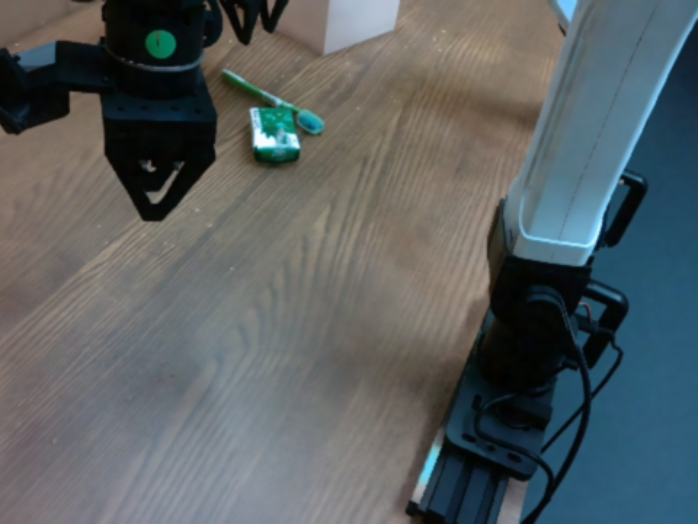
Which has the larger distance to the camera, point column 410, row 13 or point column 361, row 462? Point column 410, row 13.
Quick check: how far is point column 410, row 13 from point column 551, row 482? About 92.9 centimeters.
Need depth of point column 422, row 29 from the camera. About 114.1 centimeters.
